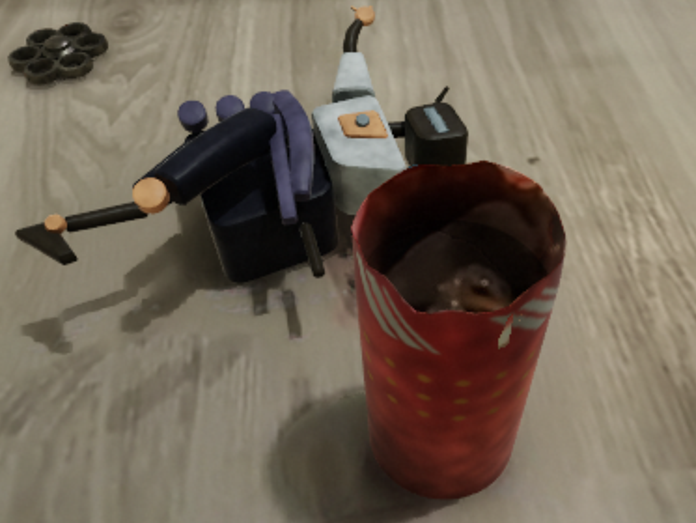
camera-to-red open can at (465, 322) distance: 17.7cm
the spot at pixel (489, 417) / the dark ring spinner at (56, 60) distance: 39.2cm
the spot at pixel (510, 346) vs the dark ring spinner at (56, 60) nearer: The spot at pixel (510, 346)
